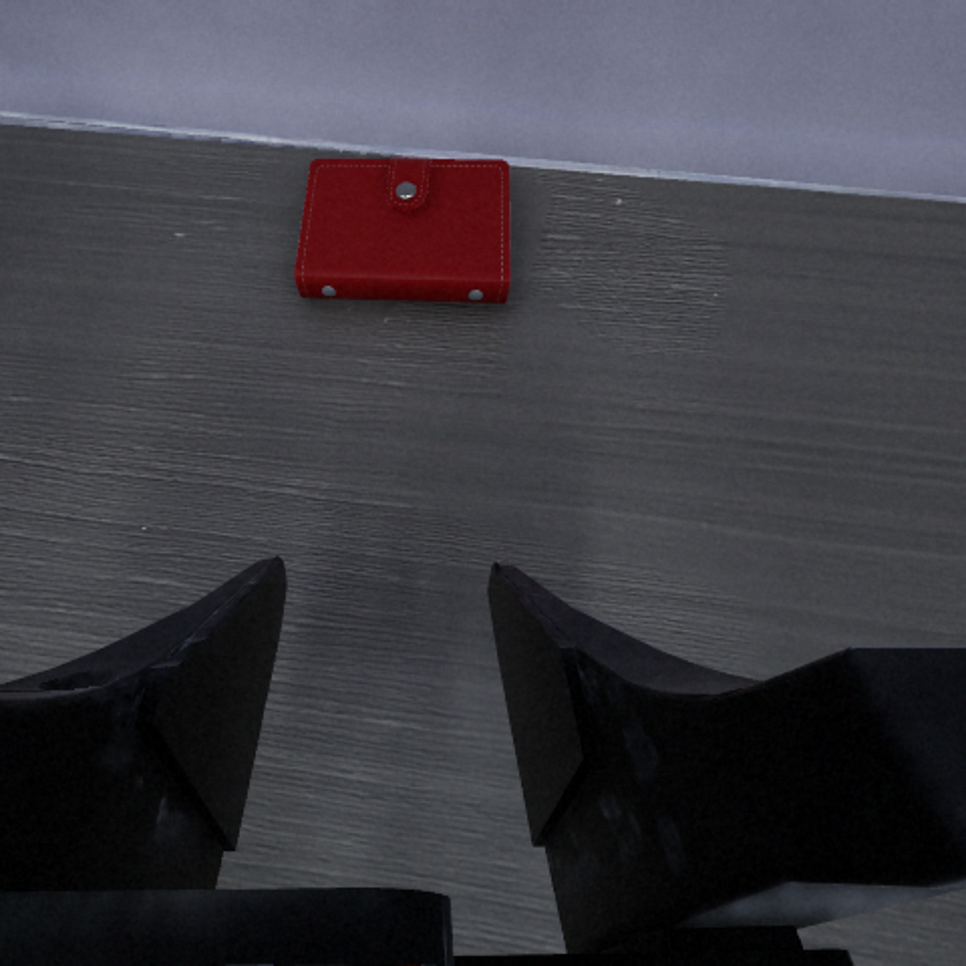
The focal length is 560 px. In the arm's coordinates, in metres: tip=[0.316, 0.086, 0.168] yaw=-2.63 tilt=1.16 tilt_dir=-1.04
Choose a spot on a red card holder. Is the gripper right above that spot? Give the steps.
Red card holder: at (429, 212)
Going straight down, the gripper lands at: (403, 606)
Error right in the picture ≈ 0.016 m
Error up in the picture ≈ 0.194 m
Picture right, in the arm's axes = (cos(yaw), sin(yaw)) = (cos(-2.63), sin(-2.63)) = (-0.872, -0.490)
Picture up, in the arm's axes = (-sin(yaw), cos(yaw)) = (0.490, -0.872)
Move = error right * picture right + error up * picture up = 0.016 * (-0.872, -0.490) + 0.194 * (0.490, -0.872) = (0.081, -0.177) m
Goal = tip + move = (0.316, 0.086) + (0.081, -0.177) = (0.397, -0.091) m
Distance to move = sqrt(0.081^2 + (-0.177)^2) = 0.195 m
Lined up (within 0.02 m)? 0.195 >= 0.02, so no
